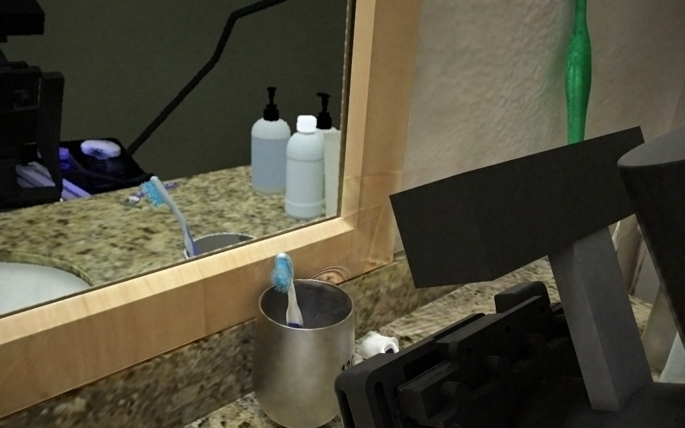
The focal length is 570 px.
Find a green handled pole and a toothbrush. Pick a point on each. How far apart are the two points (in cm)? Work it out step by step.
Green handled pole: pixel (582, 87), depth: about 72.7 cm
Toothbrush: pixel (294, 313), depth: about 42.4 cm
Gap in the image plane: about 41.6 cm
Depth gap = 72.7 - 42.4 = 30.3 cm
Total distance = sqrt(gap in the image plane^2 + depth gap^2) = sqrt(41.6^2 + 30.3^2) = 51.5 cm
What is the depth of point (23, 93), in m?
0.329
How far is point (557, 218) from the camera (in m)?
0.146
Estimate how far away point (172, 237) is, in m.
0.428
